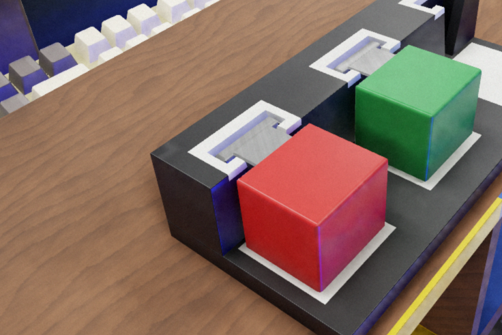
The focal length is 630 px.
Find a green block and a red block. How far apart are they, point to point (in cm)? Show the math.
Green block: pixel (421, 99), depth ≈ 15.4 cm
Red block: pixel (301, 218), depth ≈ 12.6 cm
Offset across the image ≈ 3.9 cm
Depth offset = 15.4 - 12.6 = 2.8 cm
Straight-line distance = √(offset across the image² + depth offset²) = √(3.9² + 2.8²) = 4.8 cm
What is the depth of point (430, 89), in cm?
15.7
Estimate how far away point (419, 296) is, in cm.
14.2
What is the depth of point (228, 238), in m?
0.145
